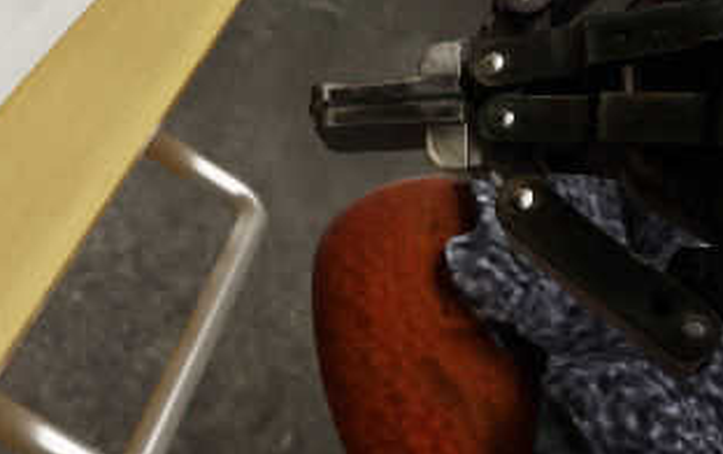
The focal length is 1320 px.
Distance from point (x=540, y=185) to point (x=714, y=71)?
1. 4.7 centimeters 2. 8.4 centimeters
1.

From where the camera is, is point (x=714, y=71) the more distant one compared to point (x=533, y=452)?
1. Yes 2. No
2.

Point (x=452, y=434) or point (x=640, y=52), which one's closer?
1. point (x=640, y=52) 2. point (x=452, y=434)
1.

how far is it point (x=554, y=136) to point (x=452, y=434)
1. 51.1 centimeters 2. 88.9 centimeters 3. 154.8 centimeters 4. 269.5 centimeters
1.

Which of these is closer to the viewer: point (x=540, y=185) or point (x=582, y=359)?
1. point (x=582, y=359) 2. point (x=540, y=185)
2.

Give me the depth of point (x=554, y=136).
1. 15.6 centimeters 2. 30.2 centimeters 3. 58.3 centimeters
2.

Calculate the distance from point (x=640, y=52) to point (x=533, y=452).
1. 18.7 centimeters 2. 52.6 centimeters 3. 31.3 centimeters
2.

